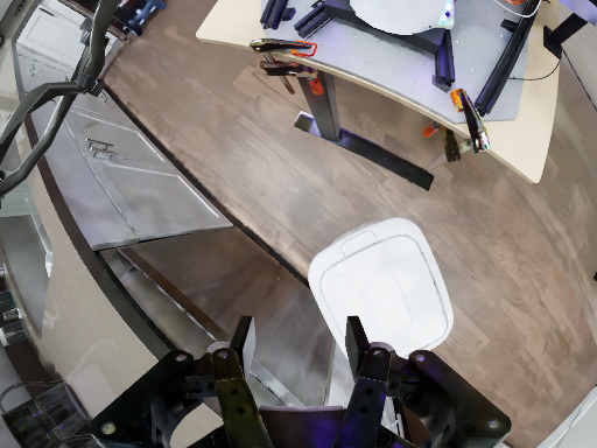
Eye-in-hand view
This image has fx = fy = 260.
Operator: How far is the point at (522,158) from where the picture was taken in mm? Leave out the unit.
Robot: 301
Operator: Along the direction of approach, how far does the point at (464,97) lie ahead of the tips in mm? Leave out the unit.
Robot: 174
Operator: What's the tool-frame vertical offset between the gripper's line and the point at (522,158) in mm? Leave out the unit. Count down as positive.
Robot: -144
Operator: Before approaching the point at (464,97), how far must I move horizontally and vertically to be lined up in mm? Leave out the unit. Use signs: + is left and down.
Robot: -237, -220
Operator: Going 400 millimetres along the direction the fingers point: short of the point at (364,82) still? (Y/N)
Robot: N
Operator: Does the point at (522,158) lie on the left-hand or right-hand side of the gripper?
Robot: right
Operator: What's the horizontal offset of the point at (364,82) from the tool tip in this view in mm? Leave out the unit. Count left as positive.
Robot: -99
